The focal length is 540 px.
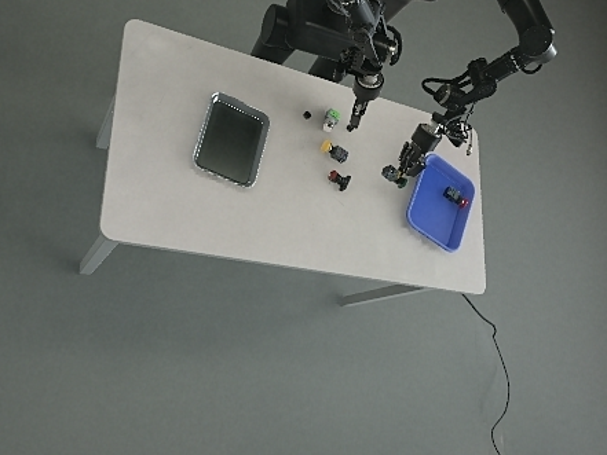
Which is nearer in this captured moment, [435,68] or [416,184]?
[416,184]

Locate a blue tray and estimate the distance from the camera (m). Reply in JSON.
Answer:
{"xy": [438, 172], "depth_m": 1.814}

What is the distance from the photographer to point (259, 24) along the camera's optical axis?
2.542 meters

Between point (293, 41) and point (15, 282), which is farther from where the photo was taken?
point (15, 282)

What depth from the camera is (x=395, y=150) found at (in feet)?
5.744

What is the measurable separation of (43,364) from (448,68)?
8.299 ft

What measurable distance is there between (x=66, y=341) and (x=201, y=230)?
81.4 cm

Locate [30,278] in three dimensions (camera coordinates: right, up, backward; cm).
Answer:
(-92.8, -17.4, -181.9)

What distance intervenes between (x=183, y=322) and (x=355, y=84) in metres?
1.122

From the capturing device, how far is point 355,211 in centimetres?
161.7

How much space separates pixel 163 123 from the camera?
1.386 meters

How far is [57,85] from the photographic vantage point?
2.020 metres

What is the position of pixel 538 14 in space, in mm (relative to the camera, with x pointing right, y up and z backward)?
(564, 511, -1345)

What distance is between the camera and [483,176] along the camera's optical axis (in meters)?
3.037

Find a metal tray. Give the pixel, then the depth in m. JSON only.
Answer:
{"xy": [225, 136], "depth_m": 1.463}

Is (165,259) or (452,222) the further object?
(165,259)

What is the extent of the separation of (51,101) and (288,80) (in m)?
0.967

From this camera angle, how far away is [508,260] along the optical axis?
297.6 centimetres

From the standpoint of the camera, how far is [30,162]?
190.9cm
